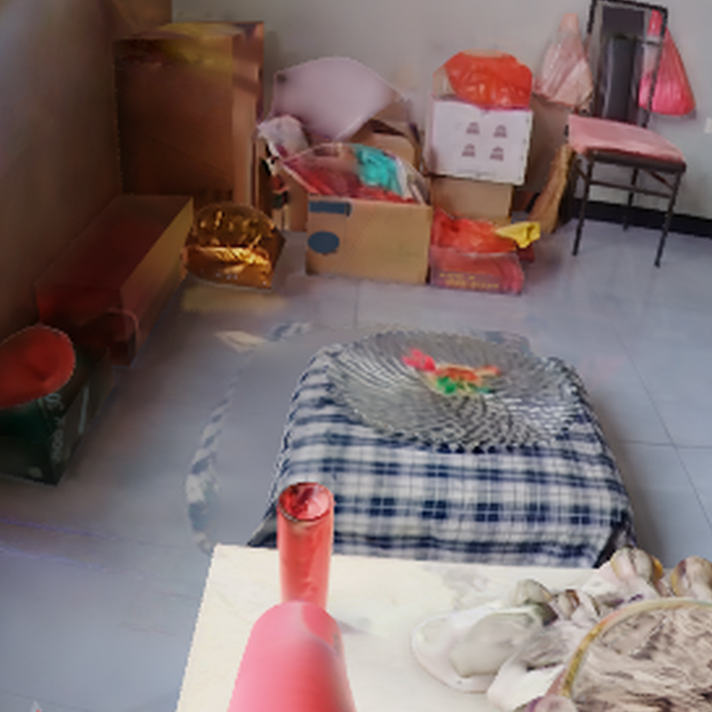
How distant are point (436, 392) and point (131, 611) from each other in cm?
67.2

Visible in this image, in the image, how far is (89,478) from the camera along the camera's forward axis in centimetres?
135.0

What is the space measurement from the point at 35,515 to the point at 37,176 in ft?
2.890

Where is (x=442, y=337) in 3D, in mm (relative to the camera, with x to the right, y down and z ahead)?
(183, -39, 1475)

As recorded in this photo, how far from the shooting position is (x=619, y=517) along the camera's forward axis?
103.7 cm

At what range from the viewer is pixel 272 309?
2.021 meters

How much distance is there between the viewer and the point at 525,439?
114.7cm

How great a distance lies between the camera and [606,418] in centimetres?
166.0

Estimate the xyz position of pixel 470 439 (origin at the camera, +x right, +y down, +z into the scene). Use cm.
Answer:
(19.0, 13.7, 113.4)

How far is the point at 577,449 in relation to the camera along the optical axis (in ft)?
3.797

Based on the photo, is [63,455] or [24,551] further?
[63,455]

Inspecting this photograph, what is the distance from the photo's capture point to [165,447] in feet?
4.783

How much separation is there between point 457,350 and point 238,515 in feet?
1.820

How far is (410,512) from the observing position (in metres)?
1.037

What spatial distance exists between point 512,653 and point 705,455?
132.0 cm

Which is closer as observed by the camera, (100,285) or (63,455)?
(63,455)
